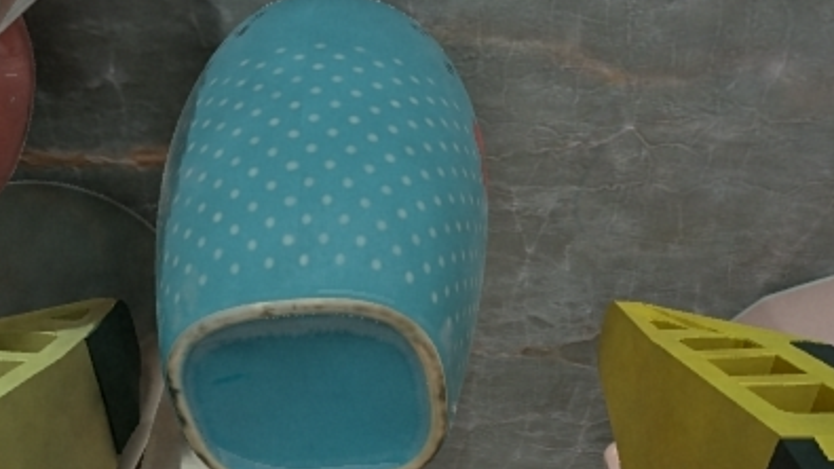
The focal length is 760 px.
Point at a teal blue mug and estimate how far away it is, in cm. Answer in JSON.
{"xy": [355, 349], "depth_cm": 12.8}
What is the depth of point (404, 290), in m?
0.122
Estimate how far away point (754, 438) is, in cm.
9.0
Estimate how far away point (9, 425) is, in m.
0.098
